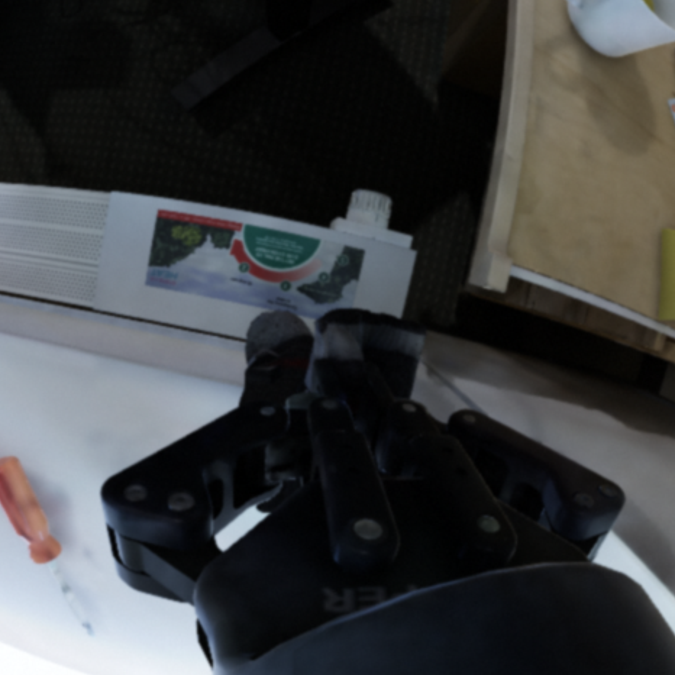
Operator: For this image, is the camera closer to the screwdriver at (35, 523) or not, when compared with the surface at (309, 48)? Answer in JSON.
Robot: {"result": true}
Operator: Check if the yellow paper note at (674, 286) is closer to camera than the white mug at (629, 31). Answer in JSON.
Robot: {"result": false}
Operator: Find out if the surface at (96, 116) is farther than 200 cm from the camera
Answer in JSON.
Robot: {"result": false}
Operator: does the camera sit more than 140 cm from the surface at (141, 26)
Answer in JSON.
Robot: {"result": false}
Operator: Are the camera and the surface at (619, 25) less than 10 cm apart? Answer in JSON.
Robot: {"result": false}
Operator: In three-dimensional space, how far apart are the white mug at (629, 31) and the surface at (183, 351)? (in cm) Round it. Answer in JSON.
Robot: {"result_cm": 49}
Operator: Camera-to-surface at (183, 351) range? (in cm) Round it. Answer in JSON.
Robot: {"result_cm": 37}
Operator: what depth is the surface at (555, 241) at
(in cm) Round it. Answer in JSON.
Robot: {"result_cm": 35}
